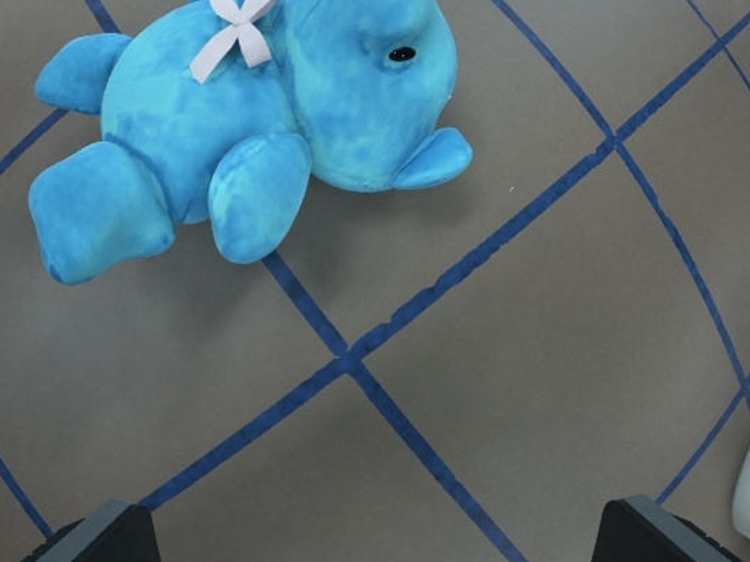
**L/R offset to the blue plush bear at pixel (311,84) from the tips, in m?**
Left 0.024 m.

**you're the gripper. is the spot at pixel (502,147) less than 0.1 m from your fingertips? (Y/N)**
N.

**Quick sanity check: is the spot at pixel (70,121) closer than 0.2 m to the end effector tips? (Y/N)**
N.

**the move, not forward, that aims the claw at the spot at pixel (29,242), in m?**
Left 0.217 m, then up 0.073 m.

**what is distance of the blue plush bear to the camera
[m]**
About 0.161 m.

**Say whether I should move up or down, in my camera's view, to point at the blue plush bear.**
Up.

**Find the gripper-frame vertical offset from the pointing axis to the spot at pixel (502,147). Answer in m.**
Up 0.132 m.

